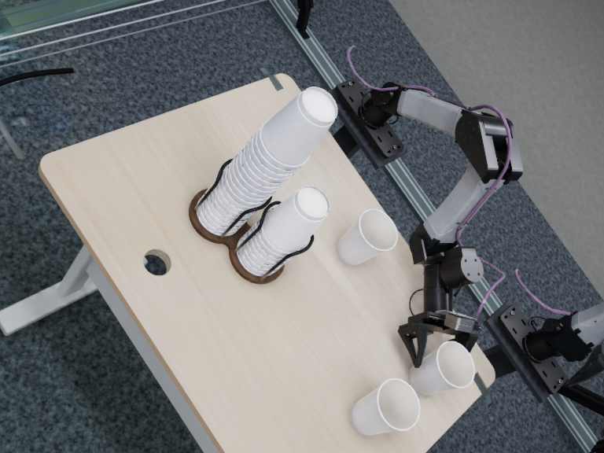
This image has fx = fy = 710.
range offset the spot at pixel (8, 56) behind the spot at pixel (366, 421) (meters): 0.86
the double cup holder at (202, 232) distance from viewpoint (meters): 1.28
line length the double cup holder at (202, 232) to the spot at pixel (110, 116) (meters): 1.03
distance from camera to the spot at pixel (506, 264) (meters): 2.74
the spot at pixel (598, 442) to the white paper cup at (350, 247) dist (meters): 1.68
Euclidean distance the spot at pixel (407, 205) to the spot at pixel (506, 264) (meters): 0.48
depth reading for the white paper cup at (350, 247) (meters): 1.37
